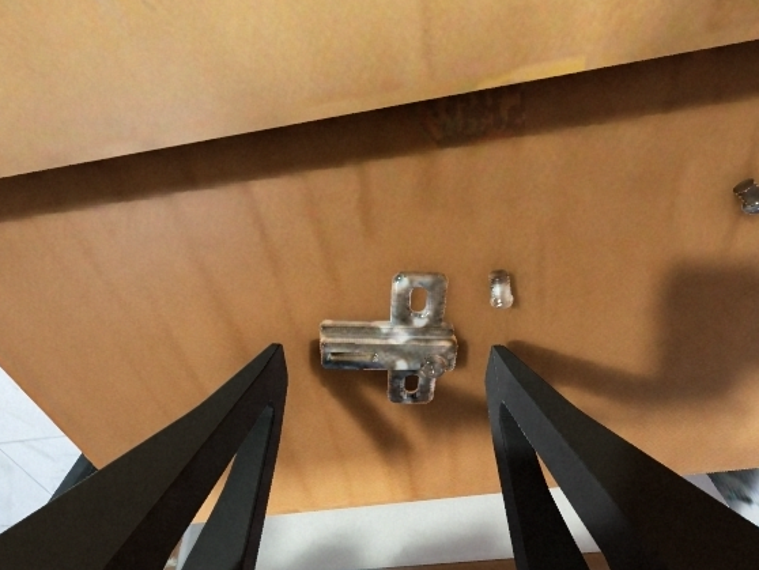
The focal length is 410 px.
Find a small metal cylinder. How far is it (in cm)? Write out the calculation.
Location: (498, 275)
Endpoints: (499, 269), (501, 308)
Size in the image = sqrt((501 - 499)^2 + (308 - 269)^2) = 39 px
Real size ≈ 1.0 cm
Distance from the camera = focal length * real size / size in the image = 410 * 1.0 / 39 = 10.5 cm
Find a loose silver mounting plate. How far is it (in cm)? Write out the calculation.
Location: (354, 346)
Endpoints: (319, 337), (455, 337)
Size in the image = 455 - 319 = 136 px
Real size ≈ 3.8 cm
Distance from the camera = focal length * real size / size in the image = 410 * 3.8 / 136 = 11.5 cm
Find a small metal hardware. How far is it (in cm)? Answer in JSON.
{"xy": [747, 192], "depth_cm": 9.2}
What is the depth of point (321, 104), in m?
0.07
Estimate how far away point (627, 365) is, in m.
0.13
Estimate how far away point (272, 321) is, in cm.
11.7
